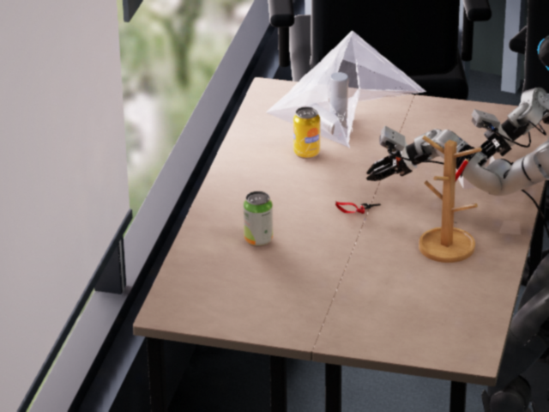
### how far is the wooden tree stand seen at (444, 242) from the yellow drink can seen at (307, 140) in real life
Between the yellow drink can seen at (307, 140) and the wooden tree stand seen at (444, 242), the distance is 0.49 meters.

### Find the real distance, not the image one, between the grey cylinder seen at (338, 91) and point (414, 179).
The distance from the grey cylinder seen at (338, 91) to point (414, 179) is 0.33 meters.

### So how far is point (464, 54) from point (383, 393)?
Point (464, 54) and point (383, 393) sit about 1.12 meters from each other.

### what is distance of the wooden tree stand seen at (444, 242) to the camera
From where the picture was taken, the wooden tree stand seen at (444, 242) is about 4.36 meters away.

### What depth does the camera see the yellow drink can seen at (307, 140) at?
Relative to the camera, the yellow drink can seen at (307, 140) sits at a depth of 4.67 meters.

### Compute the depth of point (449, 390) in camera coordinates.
The distance from the camera to point (449, 390) is 5.21 meters.

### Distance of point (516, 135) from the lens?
The estimated depth of point (516, 135) from the camera is 4.48 meters.

